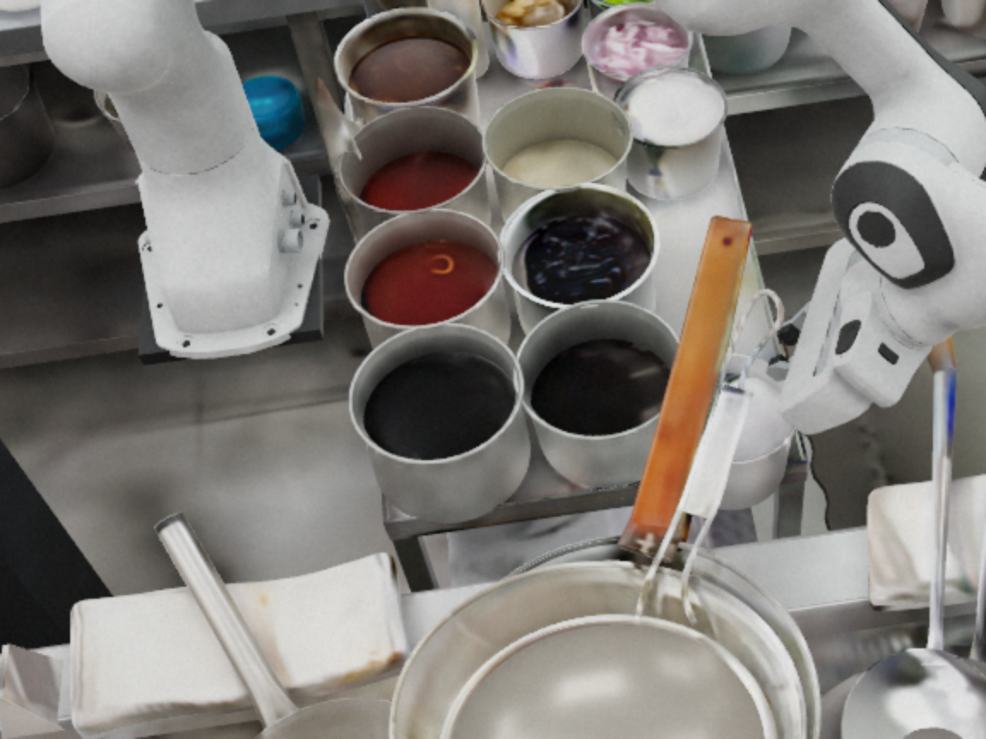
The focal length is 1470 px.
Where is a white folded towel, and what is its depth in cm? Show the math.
Location: (134, 635)
Edge pixels: (140, 593), (165, 723)
Size in pixels = √((165 − 140)² + (723 − 593)²) = 132 px
Actual size ≈ 11.6 cm
Distance from the camera = focal length × actual size ÷ size in pixels = 1470 × 11.6 ÷ 132 = 129.2 cm
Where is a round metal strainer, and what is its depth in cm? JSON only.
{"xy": [540, 695], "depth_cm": 115.7}
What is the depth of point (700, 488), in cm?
119.9
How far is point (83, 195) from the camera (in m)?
2.016
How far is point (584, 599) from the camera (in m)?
1.192
